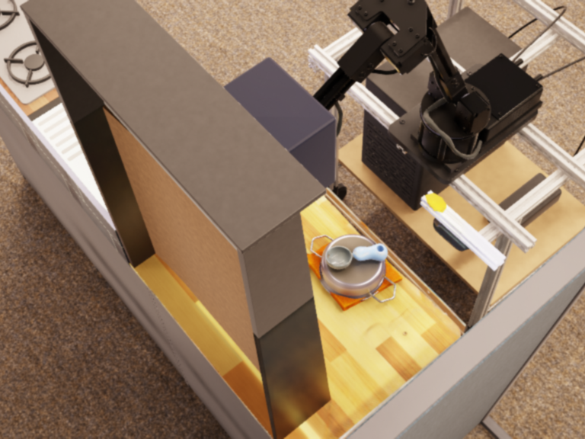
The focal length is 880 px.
[request] Out of the grey scoop at (x=342, y=256) and the point at (x=211, y=411), which one is the farther away?
[A] the point at (x=211, y=411) [B] the grey scoop at (x=342, y=256)
[reply] A
[request] Say the depth of the point at (x=519, y=372).
[A] 1.4 m [B] 0.7 m [C] 2.9 m
[reply] A
[request] How far away from the viewer does the point at (x=557, y=366) sit?
[A] 1.7 m [B] 3.2 m [C] 0.9 m [D] 6.0 m
[reply] A
